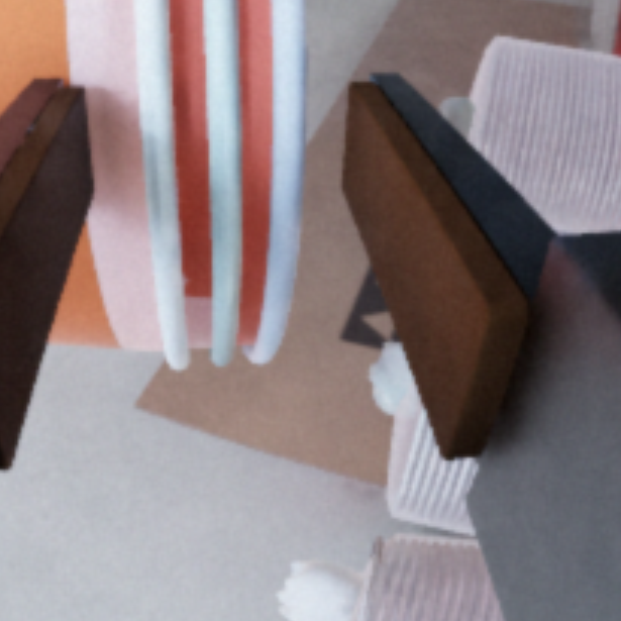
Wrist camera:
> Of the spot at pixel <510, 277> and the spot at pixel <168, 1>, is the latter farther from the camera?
yes
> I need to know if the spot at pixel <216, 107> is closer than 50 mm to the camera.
no
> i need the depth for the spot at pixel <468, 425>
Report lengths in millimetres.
47 mm
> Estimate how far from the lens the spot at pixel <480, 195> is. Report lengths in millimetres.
52 mm
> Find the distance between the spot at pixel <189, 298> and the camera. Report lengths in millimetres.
105 mm
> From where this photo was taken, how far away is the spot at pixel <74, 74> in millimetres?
74 mm
